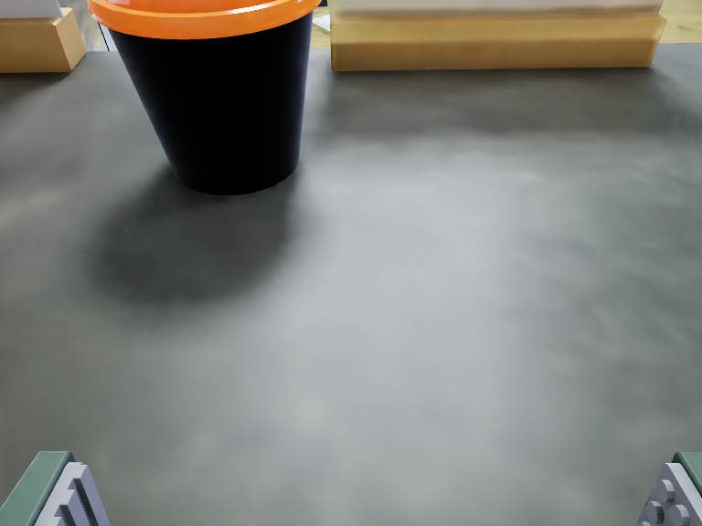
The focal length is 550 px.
which closer to fingertip, the surface at (210, 166) or the surface at (193, 343)

surface at (193, 343)

how far is the surface at (383, 373) off the gripper centerline, left or right? (in centimeters)

right by 0.7

What is the forward (approach-axis) distance from the jaw tips to the surface at (383, 373)? (in centimeters) Digits only.

6.8

